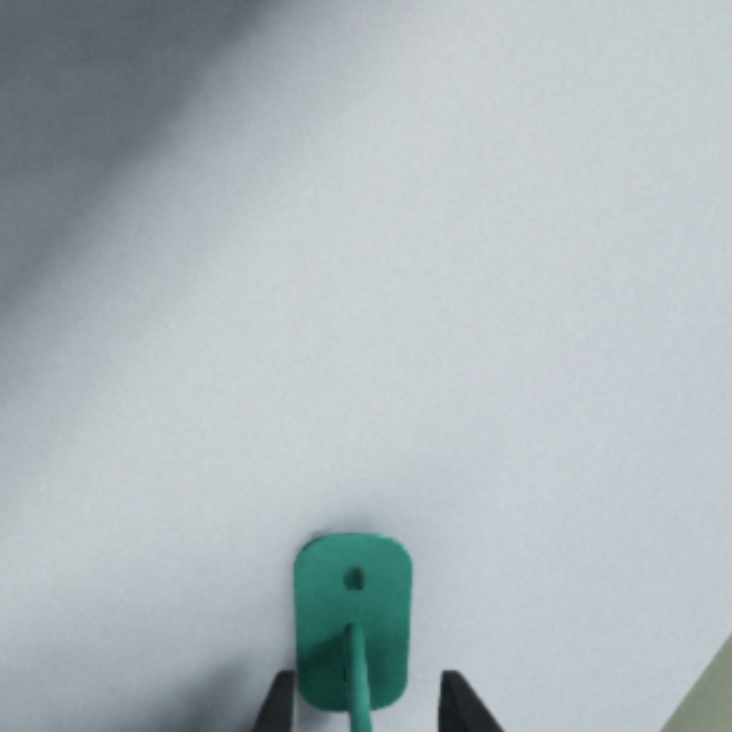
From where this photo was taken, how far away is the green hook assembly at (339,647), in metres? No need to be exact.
roughly 0.15m

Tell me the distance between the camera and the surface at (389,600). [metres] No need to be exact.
roughly 0.14m

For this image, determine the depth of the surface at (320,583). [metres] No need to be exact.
roughly 0.14m

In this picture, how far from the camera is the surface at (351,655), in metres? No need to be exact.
roughly 0.14m

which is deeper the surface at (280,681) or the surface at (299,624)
the surface at (299,624)

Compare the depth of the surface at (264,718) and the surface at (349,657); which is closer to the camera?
the surface at (264,718)

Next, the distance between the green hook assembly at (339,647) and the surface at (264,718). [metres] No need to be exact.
roughly 0.04m

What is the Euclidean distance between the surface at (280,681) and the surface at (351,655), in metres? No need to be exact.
roughly 0.02m

